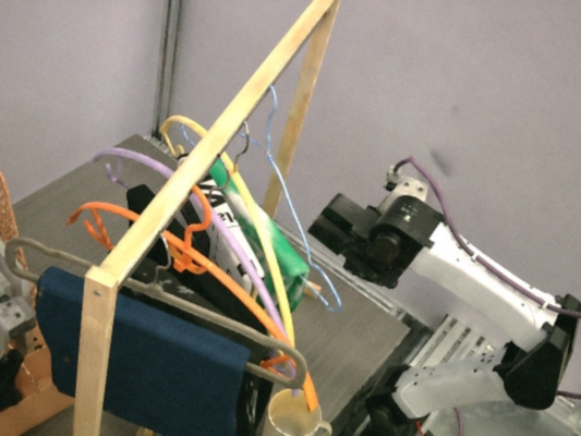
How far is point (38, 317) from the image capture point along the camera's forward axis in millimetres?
869

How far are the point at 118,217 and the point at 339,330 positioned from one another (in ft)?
1.547

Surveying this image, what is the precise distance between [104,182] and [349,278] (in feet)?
1.702

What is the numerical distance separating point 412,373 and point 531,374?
0.758 feet

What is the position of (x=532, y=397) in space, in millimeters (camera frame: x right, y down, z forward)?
(300, 223, 960)

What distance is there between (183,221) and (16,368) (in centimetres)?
28.9

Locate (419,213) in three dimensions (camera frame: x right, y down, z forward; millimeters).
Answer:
(160, -6, 962)

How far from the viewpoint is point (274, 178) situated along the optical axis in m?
1.292

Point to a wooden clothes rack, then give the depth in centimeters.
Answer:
[121,266], 65.3 centimeters

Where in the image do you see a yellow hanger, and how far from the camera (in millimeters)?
(259,230), 884 millimeters

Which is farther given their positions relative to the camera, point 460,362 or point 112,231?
point 112,231

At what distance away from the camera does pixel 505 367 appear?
977 mm

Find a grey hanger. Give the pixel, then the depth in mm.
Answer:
(291, 352), 773 mm

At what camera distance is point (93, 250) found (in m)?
1.414

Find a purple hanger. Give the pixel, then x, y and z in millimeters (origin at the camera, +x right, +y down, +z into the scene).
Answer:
[249,264], at (-46, 51, 854)

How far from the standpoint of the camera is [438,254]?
36.79 inches

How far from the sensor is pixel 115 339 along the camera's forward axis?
84.6 centimetres

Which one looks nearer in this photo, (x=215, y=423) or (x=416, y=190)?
(x=215, y=423)

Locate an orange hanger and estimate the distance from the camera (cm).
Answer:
(206, 264), 82.0 cm

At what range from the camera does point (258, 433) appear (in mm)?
1225

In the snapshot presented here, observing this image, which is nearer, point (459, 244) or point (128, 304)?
point (128, 304)

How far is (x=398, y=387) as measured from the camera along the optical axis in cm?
112.8
